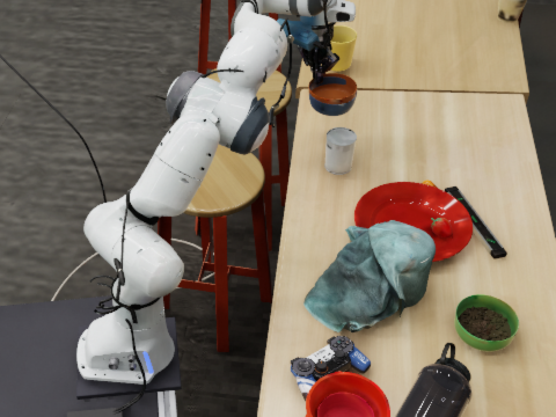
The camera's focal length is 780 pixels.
**how wide would u say the teal towel at x=403, y=251 is
(in m) Round it.**
0.2

**Is the green bowl at x=512, y=317 small enough across to fit a 0.09 meters opening?**
No.

**longest dimension the white can at x=335, y=139
(in m) Round it.**
0.1

